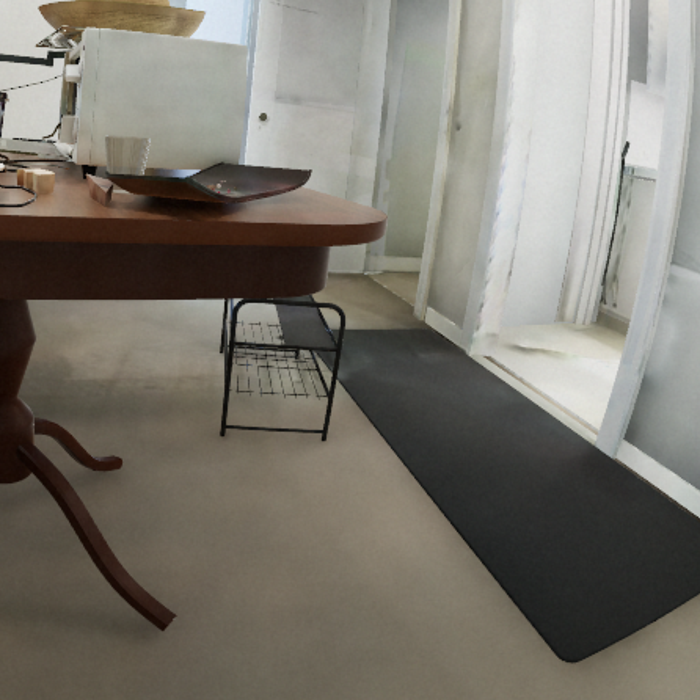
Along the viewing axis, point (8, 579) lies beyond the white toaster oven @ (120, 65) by 33 cm.
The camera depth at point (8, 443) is 91 cm.
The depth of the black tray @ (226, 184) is 68 cm.
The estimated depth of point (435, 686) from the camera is 94 cm.
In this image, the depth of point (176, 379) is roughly 196 cm.
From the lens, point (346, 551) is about 128 cm away.
